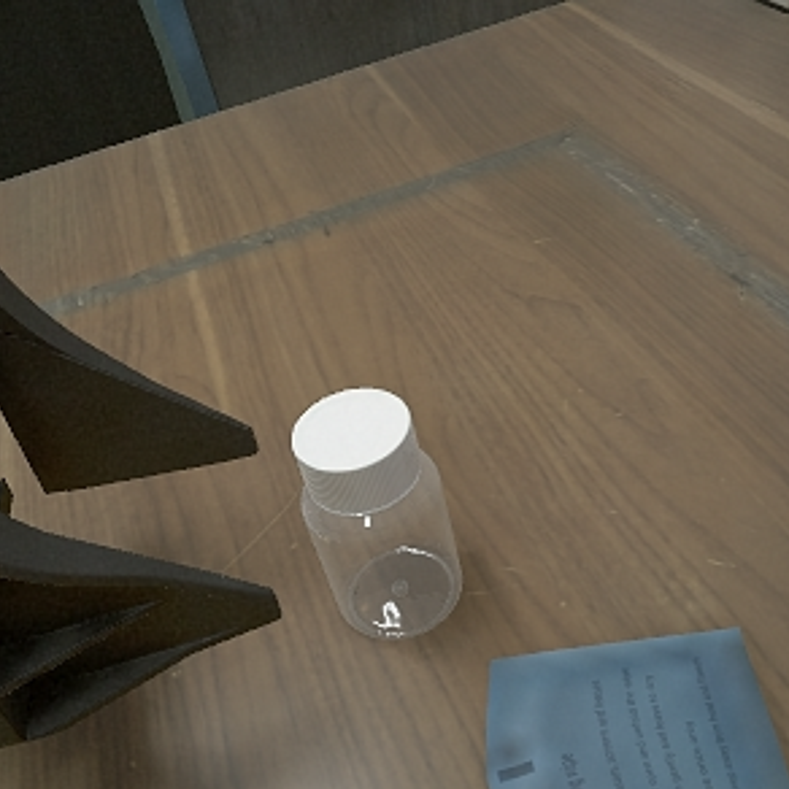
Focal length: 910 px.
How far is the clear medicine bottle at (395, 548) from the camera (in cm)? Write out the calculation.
Physical size ≈ 4.3 cm
Edge pixels: (324, 572), (450, 531)
Size in the image = √((450 − 324)² + (572 − 531)²) = 133 px
Distance = focal length × physical size / size in the image = 910 × 4.3 / 133 = 29.4 cm
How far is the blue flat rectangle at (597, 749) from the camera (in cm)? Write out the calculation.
Physical size ≈ 8.2 cm
Edge pixels: (486, 768), (769, 720)
Size in the image = √((769 − 486)² + (768 − 720)²) = 287 px
Distance = focal length × physical size / size in the image = 910 × 8.2 / 287 = 26.0 cm
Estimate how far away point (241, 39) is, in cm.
181.5
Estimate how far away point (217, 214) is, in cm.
57.5
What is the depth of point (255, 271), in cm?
51.4
